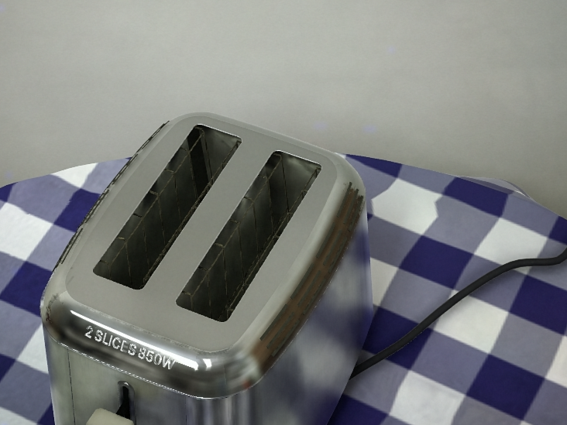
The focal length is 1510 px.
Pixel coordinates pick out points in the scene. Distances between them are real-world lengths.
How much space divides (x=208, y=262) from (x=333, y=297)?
8.0 centimetres

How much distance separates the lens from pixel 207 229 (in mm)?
920

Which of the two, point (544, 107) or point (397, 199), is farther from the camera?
point (544, 107)

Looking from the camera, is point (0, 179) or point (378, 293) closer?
point (378, 293)

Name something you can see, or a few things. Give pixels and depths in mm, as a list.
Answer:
- silver toaster (226,329): 871 mm

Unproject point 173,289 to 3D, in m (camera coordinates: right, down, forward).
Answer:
(-0.065, 0.045, 0.891)

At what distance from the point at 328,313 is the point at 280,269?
56 mm

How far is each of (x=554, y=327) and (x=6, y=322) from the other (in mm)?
400

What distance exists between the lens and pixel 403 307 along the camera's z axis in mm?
1110

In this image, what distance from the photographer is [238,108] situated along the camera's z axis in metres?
1.308

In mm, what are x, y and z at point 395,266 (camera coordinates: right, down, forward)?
(84, 41, 1135)

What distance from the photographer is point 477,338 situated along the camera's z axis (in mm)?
1090

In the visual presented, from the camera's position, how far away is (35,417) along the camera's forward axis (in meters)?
1.058

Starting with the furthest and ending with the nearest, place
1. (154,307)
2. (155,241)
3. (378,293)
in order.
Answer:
1. (378,293)
2. (155,241)
3. (154,307)

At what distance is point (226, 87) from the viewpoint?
128.8cm

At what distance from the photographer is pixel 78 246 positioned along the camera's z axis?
916 mm

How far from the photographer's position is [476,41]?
1.258 m

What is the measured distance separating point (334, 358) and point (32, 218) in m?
0.312
